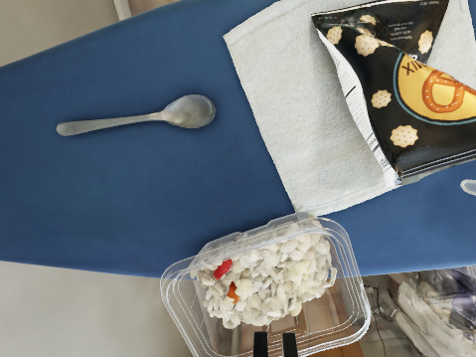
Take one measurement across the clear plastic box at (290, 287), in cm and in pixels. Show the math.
True span ≈ 18.1 cm
Endpoints: (175, 323), (357, 267)
Span in the image = sqrt((357 - 175)^2 + (323 - 267)^2) = 190 px
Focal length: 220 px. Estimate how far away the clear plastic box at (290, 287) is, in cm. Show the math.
Distance = focal length * true span / span in the image = 220 * 18.1 / 190 = 21.0 cm
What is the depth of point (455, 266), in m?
0.286
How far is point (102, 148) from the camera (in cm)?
24.6
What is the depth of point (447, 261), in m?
0.282
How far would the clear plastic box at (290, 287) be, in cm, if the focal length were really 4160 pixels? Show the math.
Distance = focal length * true span / span in the image = 4160 * 18.1 / 190 = 396.3 cm
